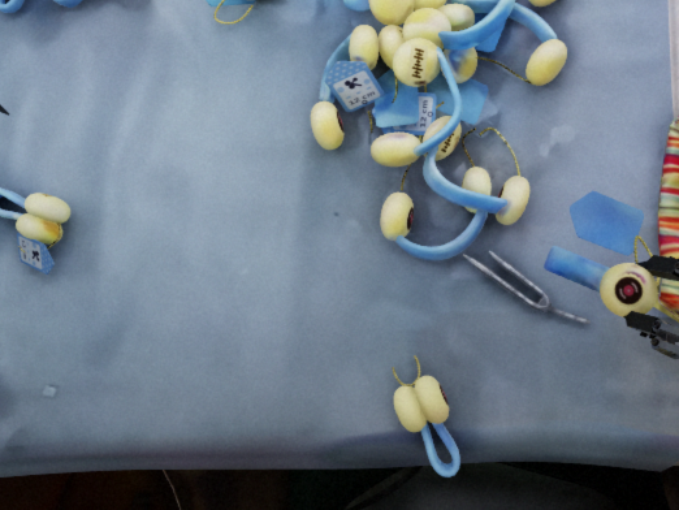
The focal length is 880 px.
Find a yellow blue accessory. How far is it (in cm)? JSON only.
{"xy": [626, 284], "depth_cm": 67.9}
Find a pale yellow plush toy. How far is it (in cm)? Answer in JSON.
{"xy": [511, 193], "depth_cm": 79.2}
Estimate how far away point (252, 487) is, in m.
1.235
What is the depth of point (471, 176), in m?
0.802
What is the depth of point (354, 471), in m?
1.471
